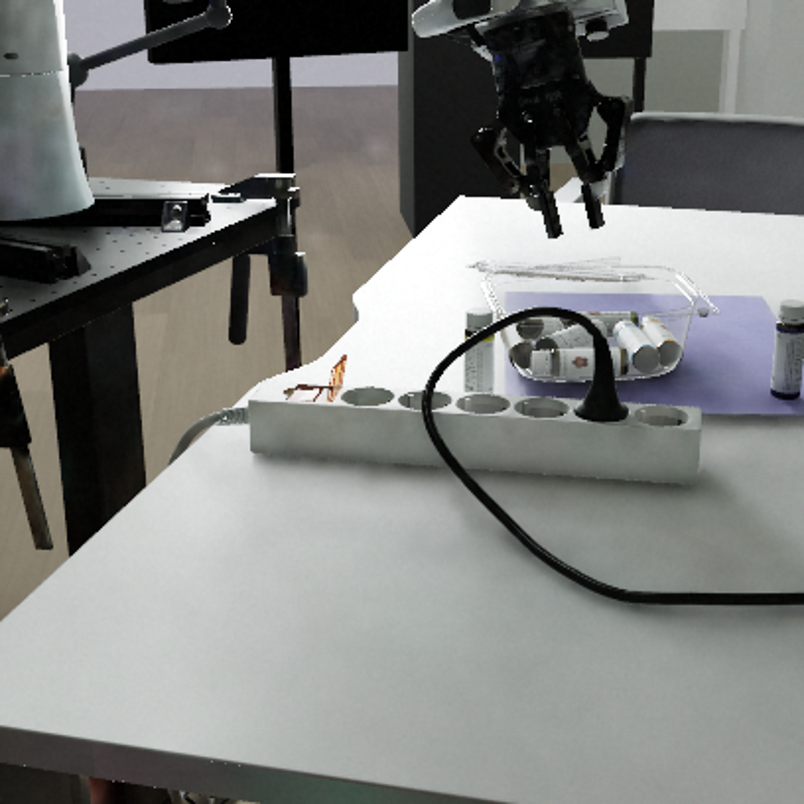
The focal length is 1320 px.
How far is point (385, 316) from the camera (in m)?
1.265
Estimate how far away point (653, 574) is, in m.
0.791
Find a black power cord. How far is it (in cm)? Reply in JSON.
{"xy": [734, 598], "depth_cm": 74.3}
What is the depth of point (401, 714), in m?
0.655
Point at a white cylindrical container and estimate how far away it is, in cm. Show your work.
Location: (789, 369)
Edges: (785, 400), (791, 323)
Size in the image = sqrt((791 - 785)^2 + (400 - 323)^2) = 77 px
True size: about 6.4 cm
Distance from the camera = focal length * true size / size in the image = 1320 * 6.4 / 77 = 109.7 cm
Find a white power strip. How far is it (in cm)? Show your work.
Location: (651, 456)
Edges: (562, 474), (568, 398)
Size in the image = sqrt((568 - 562)^2 + (474 - 398)^2) = 76 px
True size: about 5.7 cm
Distance from the camera = focal length * true size / size in the image = 1320 * 5.7 / 76 = 99.0 cm
